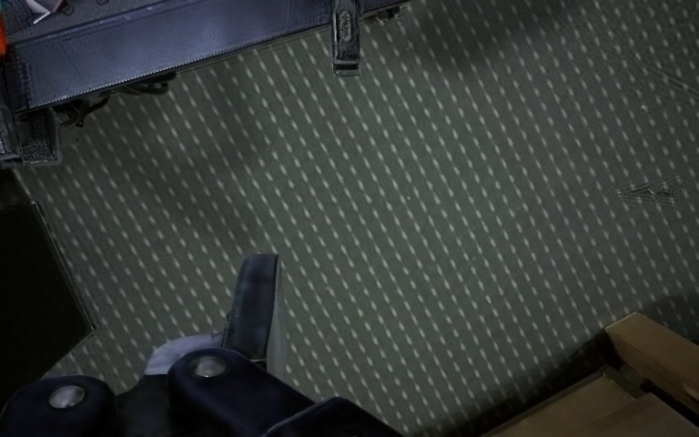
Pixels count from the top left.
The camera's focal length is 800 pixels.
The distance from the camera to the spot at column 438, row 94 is 133 centimetres.
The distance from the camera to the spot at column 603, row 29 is 134 centimetres.
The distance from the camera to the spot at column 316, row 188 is 133 centimetres.
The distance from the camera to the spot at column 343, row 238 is 135 centimetres.
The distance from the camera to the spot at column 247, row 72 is 131 centimetres.
